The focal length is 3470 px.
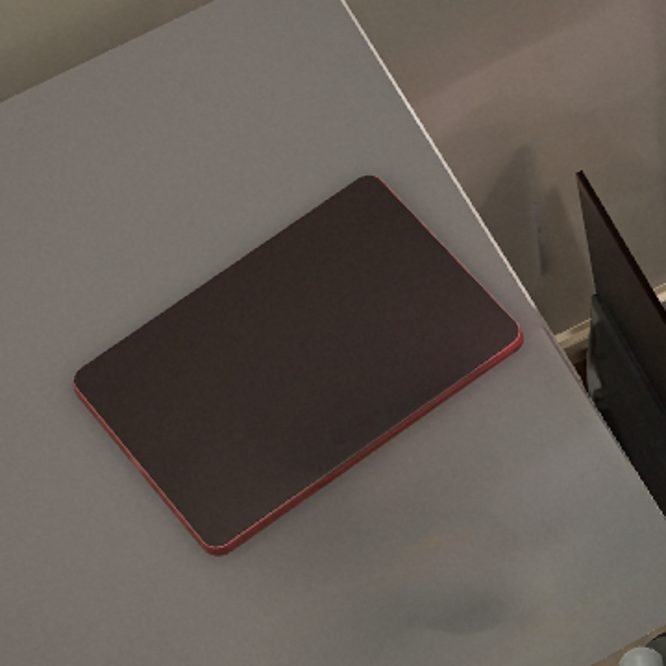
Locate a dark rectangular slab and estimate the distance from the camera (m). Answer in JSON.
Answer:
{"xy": [352, 354], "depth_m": 2.245}

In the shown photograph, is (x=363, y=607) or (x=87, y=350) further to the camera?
(x=87, y=350)

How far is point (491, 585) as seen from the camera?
7.038 feet

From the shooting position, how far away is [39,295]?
7.627 feet

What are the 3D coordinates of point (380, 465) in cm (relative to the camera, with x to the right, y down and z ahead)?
(3.0, 8.4, 220.6)

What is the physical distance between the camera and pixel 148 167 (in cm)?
236.7

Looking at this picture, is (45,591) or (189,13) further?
(189,13)

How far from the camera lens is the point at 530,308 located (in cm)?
225.2

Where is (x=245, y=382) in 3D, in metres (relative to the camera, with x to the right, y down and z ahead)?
(-0.057, 0.032, 2.247)

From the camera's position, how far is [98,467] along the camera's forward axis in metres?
2.24

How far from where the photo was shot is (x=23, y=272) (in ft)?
7.67

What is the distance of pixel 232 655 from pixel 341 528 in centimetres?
10.9

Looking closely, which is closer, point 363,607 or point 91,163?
point 363,607

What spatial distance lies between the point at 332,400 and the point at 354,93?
0.829ft

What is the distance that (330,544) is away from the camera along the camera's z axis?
2.18m

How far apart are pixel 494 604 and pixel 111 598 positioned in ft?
0.80

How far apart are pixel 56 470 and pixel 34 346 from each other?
3.93 inches

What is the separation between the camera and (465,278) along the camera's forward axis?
2.26m
